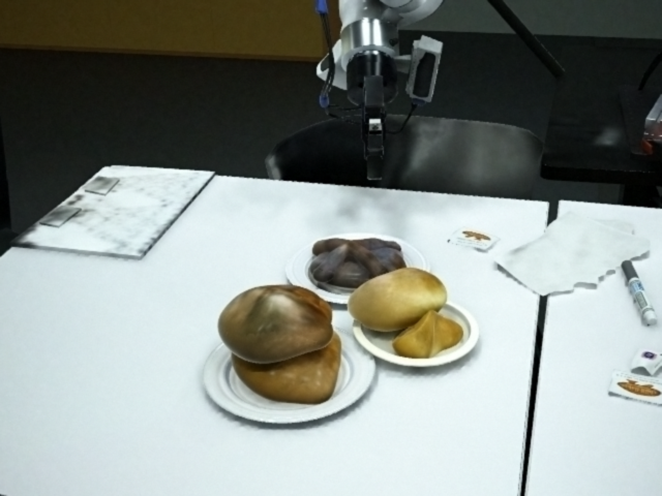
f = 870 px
The additional distance from the camera to the white napkin @ (563, 253), beyond the small golden bread @ (395, 300), is two hundred three millimetres.
The additional distance from the camera to the point at (432, 73), beyond the large brown bread @ (248, 336), is three hundred eighty-six millimetres.
The additional distance from the camera to the point at (364, 211), beyond the point at (351, 335), is three hundred eleven millimetres.
Measured from the camera, the point at (658, 101) is one thousand five hundred twenty millimetres away.
